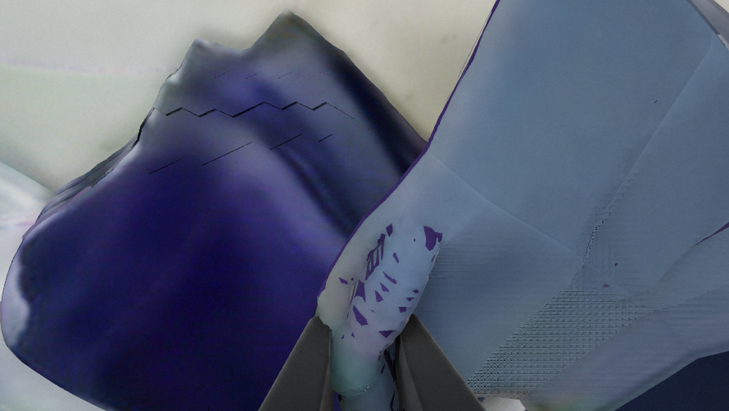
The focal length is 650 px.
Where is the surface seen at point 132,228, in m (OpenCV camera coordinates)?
(-0.092, 0.009, 0.256)

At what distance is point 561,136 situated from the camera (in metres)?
0.111

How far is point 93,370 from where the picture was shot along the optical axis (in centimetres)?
30.3

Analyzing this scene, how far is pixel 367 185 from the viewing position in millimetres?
254

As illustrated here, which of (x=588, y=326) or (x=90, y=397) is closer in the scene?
(x=588, y=326)

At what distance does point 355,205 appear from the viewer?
257mm

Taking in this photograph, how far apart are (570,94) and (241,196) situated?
16.4 cm

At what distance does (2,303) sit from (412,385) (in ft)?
0.820

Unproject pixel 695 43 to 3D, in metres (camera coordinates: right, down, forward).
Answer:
(0.061, -0.030, 0.120)

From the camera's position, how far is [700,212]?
14.1 cm

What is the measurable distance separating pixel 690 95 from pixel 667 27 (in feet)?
0.044

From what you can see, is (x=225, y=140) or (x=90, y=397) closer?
(x=225, y=140)

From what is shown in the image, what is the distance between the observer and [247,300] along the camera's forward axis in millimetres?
275

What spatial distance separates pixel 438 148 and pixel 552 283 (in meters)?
0.037

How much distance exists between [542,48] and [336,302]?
0.178 feet

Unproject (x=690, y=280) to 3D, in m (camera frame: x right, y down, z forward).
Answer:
(0.085, 0.020, 0.169)

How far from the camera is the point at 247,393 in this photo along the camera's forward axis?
0.301 m

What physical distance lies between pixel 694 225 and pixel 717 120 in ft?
0.083

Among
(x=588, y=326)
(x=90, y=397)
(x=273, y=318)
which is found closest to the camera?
(x=588, y=326)

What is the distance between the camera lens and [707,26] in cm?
12.2

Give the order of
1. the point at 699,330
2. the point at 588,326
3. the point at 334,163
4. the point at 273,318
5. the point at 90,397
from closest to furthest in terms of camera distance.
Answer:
the point at 588,326
the point at 699,330
the point at 334,163
the point at 273,318
the point at 90,397

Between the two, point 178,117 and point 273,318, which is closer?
point 178,117

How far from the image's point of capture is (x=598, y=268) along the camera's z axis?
0.129 metres
